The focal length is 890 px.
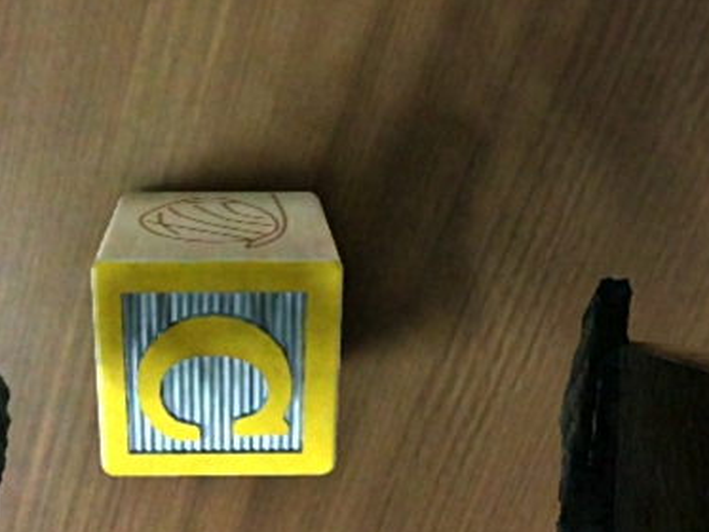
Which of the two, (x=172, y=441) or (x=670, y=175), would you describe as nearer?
(x=172, y=441)

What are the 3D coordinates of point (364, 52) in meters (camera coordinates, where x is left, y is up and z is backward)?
(-0.001, 0.030, -0.126)

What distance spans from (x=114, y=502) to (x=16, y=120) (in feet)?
0.214

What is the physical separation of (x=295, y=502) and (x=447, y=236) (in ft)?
0.170

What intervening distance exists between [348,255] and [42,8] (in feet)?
0.187

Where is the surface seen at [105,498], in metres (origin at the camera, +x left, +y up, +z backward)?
(0.041, -0.039, -0.146)

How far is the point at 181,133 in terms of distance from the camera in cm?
12.7

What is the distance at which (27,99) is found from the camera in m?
0.122

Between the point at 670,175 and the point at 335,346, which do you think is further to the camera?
the point at 670,175

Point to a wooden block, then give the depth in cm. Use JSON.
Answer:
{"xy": [172, 274], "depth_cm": 10.3}

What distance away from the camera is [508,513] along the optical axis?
15.7cm

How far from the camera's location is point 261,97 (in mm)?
126

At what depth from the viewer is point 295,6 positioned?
12.3 cm

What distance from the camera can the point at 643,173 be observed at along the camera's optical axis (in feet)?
0.454

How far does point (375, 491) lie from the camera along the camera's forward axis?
0.498 ft

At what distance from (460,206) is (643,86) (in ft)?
0.100

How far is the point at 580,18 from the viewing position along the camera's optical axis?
0.423 ft
